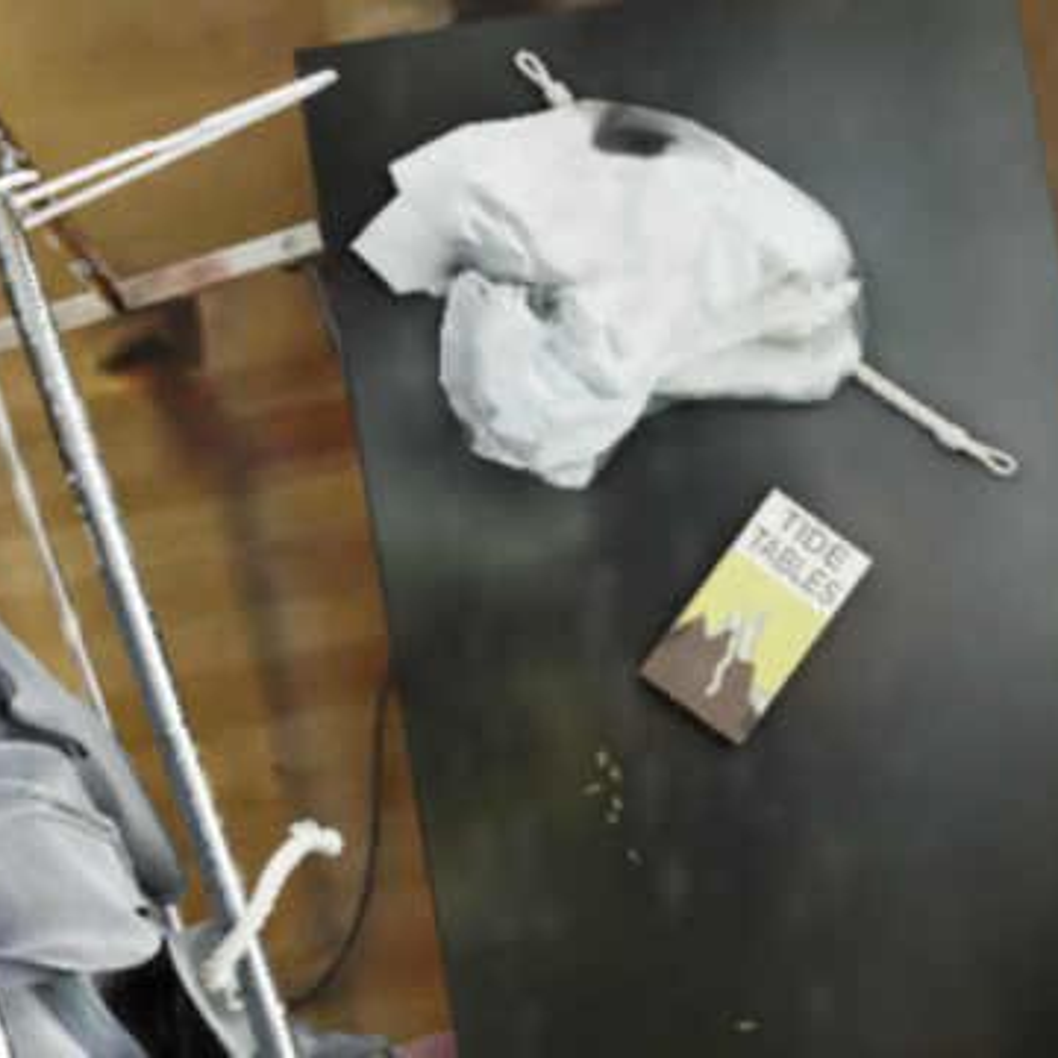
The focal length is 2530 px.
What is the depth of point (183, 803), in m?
1.439
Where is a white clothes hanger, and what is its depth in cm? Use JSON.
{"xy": [207, 124], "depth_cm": 159.8}
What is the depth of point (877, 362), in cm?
193.7
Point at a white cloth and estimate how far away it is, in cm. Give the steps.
Location: (603, 216)
Opposite edges: (441, 338), (813, 200)
Span in the image = √((813 - 441)² + (338 - 200)²) = 397 px
Actual span ≈ 29.5 cm
Distance = focal length · actual span / span in the image = 2530 · 29.5 / 397 = 188.0 cm
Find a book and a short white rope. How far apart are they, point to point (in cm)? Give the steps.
Book: at (774, 574), depth ≈ 189.6 cm
Short white rope: at (868, 374), depth ≈ 192.4 cm
Offset in the image plane ≈ 16.7 cm
Depth offset = 192.4 - 189.6 = 2.8 cm
Total distance = √(offset in the image plane² + depth offset²) = √(16.7² + 2.8²) = 16.9 cm
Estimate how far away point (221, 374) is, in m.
2.316
